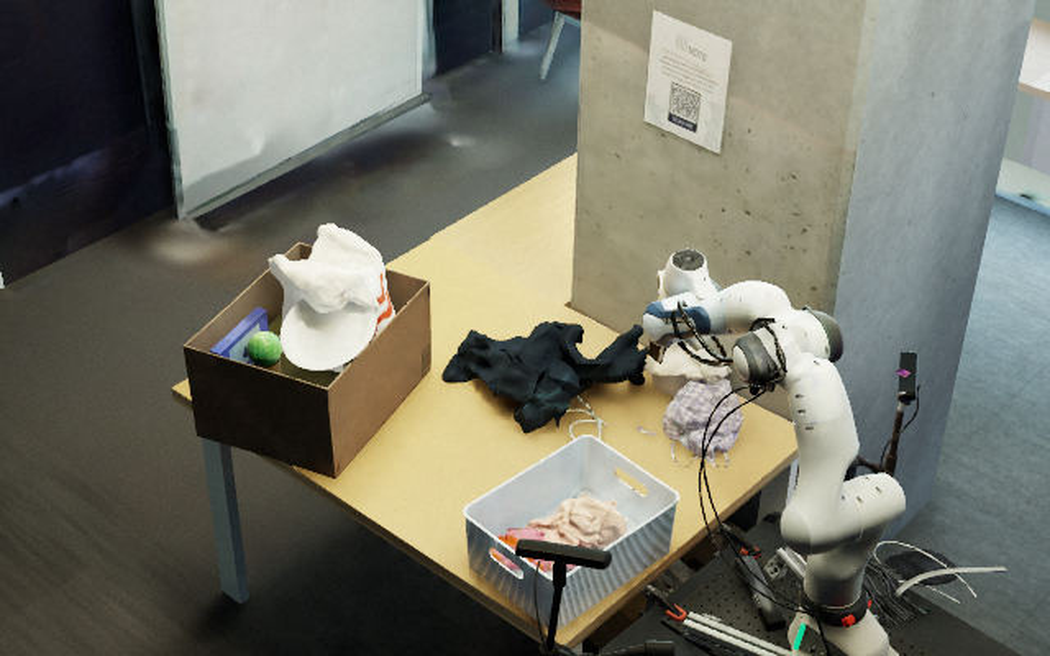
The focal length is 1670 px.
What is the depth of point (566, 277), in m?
4.46
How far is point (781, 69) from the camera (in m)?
3.54
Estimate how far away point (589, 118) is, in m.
3.99
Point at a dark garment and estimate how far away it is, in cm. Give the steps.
Pixel: (529, 369)
Edges: (540, 323), (551, 419)
Span in pixels = √((551 - 540)² + (419 - 323)²) = 97 px
Actual span ≈ 23.4 cm
Depth = focal length · actual span / span in pixels = 1670 · 23.4 / 97 = 402.9 cm
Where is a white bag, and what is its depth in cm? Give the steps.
Pixel: (315, 277)
Edges: (283, 298), (385, 273)
Span in pixels = √((385 - 283)² + (298 - 273)²) = 105 px
Actual span ≈ 24.4 cm
Depth = focal length · actual span / span in pixels = 1670 · 24.4 / 105 = 388.1 cm
